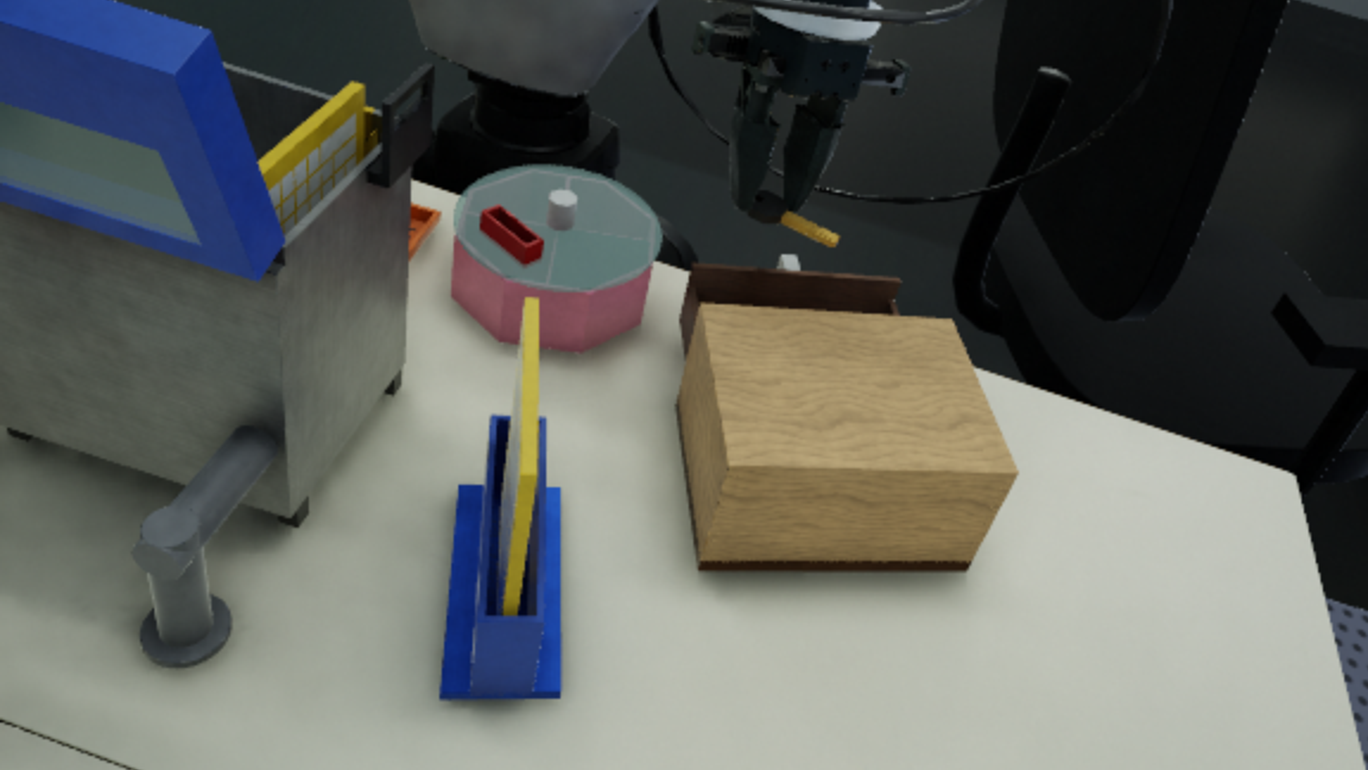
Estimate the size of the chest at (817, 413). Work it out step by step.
Physical size ≈ 16.5 cm
Endpoints: (677, 413), (992, 413)
Apparent size = 992 − 677 = 315 px
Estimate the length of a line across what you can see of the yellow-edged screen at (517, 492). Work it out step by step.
Physical size ≈ 12.2 cm
Endpoints: (504, 615), (539, 308)
Apparent size = √((539 − 504)² + (615 − 308)²) = 309 px
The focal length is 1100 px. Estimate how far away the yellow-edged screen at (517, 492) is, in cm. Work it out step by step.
Distance from the camera = focal length × physical size ÷ apparent size = 1100 × 12.2 ÷ 309 = 43.4 cm
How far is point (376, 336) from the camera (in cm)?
53.2
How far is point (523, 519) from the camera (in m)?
0.404
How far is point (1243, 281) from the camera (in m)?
1.413
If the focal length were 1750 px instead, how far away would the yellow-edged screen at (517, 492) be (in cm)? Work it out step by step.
Distance from the camera = focal length × physical size ÷ apparent size = 1750 × 12.2 ÷ 309 = 69.1 cm
